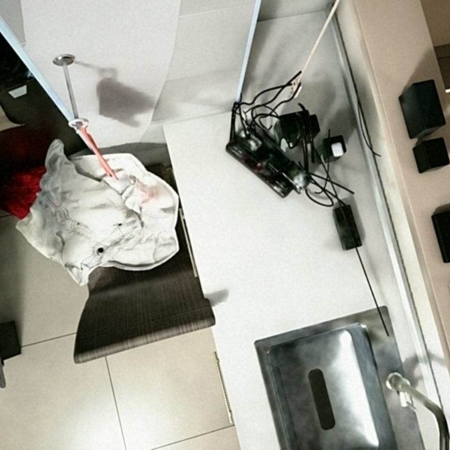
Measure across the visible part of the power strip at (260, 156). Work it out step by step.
Actual size ≈ 25.7 cm
Endpoints: (237, 133), (299, 194)
Size in pixels = √((299 − 237)² + (194 − 133)²) = 87 px
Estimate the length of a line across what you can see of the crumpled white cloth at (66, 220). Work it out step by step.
Actual size ≈ 30.1 cm
Endpoints: (39, 251), (101, 182)
Size in pixels = √((101 − 39)² + (251 − 182)²) = 93 px
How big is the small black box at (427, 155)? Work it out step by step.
Actual size ≈ 8.3 cm
Endpoints: (415, 159), (446, 150)
Size in pixels = √((446 − 415)² + (159 − 150)²) = 32 px
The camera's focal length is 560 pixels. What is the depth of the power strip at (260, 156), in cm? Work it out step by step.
Depth = focal length × actual size ÷ size in pixels = 560 × 25.7 ÷ 87 = 165.4 cm
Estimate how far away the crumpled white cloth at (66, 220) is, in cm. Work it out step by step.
Depth = focal length × actual size ÷ size in pixels = 560 × 30.1 ÷ 93 = 181.2 cm
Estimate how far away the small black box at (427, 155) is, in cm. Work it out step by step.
Depth = focal length × actual size ÷ size in pixels = 560 × 8.3 ÷ 32 = 145.2 cm
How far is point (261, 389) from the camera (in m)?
1.60
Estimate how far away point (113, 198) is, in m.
1.74
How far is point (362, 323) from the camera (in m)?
1.66
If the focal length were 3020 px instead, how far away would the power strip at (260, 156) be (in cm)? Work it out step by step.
Depth = focal length × actual size ÷ size in pixels = 3020 × 25.7 ÷ 87 = 892.1 cm
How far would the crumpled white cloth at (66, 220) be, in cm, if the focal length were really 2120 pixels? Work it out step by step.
Depth = focal length × actual size ÷ size in pixels = 2120 × 30.1 ÷ 93 = 686.2 cm
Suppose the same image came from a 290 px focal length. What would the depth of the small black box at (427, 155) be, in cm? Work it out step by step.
Depth = focal length × actual size ÷ size in pixels = 290 × 8.3 ÷ 32 = 75.2 cm
